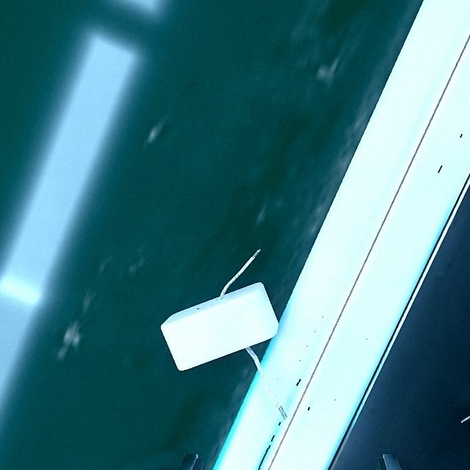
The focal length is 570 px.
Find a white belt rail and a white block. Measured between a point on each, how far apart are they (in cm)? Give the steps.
White belt rail: at (395, 253), depth: about 21.7 cm
White block: at (228, 327), depth: about 20.2 cm
Offset across the image: about 6.7 cm
Depth offset = 21.7 - 20.2 = 1.5 cm
Distance = sqrt(offset across the image^2 + depth offset^2) = sqrt(6.7^2 + 1.5^2) = 6.9 cm
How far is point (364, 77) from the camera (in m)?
0.211
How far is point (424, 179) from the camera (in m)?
0.213
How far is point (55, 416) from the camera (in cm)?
22.9
